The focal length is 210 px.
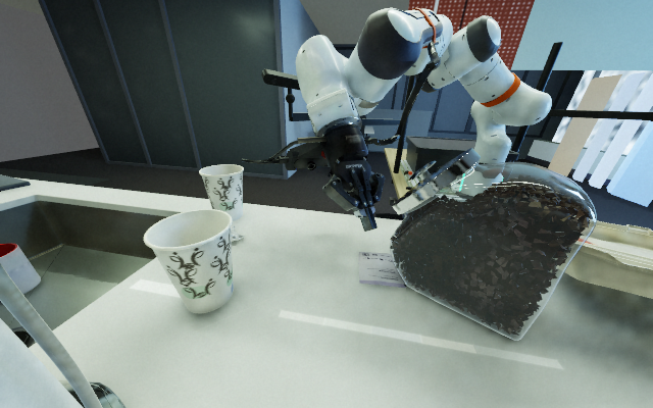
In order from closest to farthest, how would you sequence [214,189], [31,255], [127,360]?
[127,360]
[214,189]
[31,255]

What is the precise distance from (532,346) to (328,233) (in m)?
0.333

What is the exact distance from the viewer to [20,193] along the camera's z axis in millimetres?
586

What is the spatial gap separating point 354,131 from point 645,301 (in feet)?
1.665

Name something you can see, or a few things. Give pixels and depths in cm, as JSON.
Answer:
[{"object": "coffee jar", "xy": [494, 271], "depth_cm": 23.1}, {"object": "paper cup", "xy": [231, 179], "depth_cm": 43.9}]

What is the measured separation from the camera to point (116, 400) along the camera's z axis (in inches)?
6.39

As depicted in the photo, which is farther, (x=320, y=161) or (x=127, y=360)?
(x=320, y=161)

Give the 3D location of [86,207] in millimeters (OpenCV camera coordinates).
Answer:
(-660, 10, 574)

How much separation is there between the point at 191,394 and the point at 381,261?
0.954 ft

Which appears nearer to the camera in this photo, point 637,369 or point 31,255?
point 637,369

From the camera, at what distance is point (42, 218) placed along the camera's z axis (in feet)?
1.976

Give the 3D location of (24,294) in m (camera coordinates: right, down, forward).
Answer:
(-0.701, 0.210, 0.486)

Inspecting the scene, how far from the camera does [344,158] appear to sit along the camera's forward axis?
34.8 cm

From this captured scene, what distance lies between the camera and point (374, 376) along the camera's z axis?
213 millimetres

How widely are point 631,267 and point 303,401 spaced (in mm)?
389

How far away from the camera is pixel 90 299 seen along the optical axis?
47.9 cm

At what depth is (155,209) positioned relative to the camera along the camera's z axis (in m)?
0.528

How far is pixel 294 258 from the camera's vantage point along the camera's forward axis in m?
0.374
